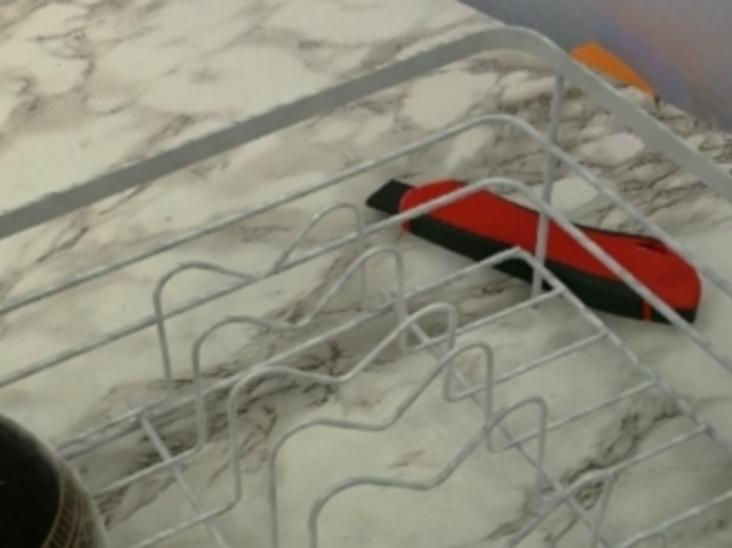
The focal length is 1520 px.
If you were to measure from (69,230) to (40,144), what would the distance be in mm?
78

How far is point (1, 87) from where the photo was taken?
0.815 metres

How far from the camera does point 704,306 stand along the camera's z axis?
0.629m

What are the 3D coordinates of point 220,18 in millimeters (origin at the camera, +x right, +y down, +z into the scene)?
(-82, -143, 851)

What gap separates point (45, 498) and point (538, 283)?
235mm

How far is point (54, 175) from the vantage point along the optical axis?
29.38 inches

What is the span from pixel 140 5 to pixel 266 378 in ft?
1.088

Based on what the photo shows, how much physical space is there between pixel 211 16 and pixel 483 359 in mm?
327

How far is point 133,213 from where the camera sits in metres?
0.716

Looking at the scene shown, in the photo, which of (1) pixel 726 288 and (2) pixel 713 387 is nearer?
(1) pixel 726 288

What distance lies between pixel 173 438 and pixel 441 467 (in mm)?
107

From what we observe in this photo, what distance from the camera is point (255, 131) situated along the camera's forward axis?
55.9cm

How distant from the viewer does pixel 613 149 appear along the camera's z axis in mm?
720

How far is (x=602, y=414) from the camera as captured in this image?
0.586 metres

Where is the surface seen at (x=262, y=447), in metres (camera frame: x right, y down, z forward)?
(-0.040, 0.067, 0.590)

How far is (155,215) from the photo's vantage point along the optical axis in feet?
2.340

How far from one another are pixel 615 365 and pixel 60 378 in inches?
8.96

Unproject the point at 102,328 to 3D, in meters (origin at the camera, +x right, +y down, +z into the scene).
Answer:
(-0.113, 0.023, 0.654)

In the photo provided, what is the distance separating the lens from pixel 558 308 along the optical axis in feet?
2.087
